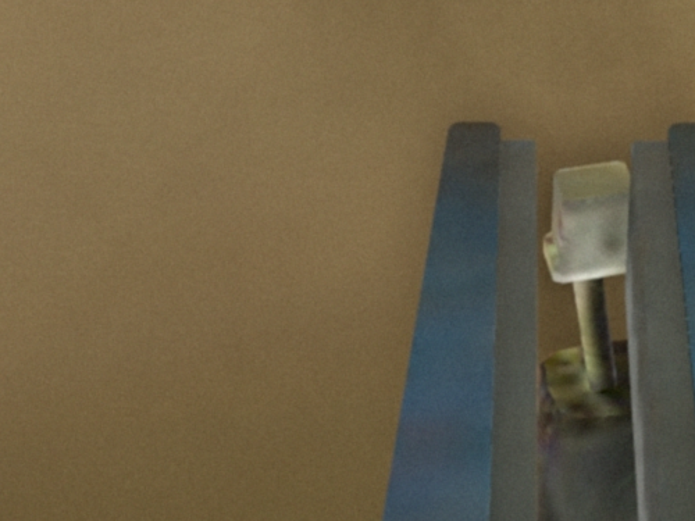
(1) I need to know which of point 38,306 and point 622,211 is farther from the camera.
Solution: point 38,306
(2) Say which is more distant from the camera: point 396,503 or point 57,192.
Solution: point 57,192
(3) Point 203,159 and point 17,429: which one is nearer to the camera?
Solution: point 203,159
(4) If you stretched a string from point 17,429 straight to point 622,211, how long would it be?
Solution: 7.5 centimeters
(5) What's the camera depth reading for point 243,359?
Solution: 17.6 centimeters
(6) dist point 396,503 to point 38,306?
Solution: 7.0 centimeters
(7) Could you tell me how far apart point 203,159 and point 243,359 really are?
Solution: 3.0 centimeters
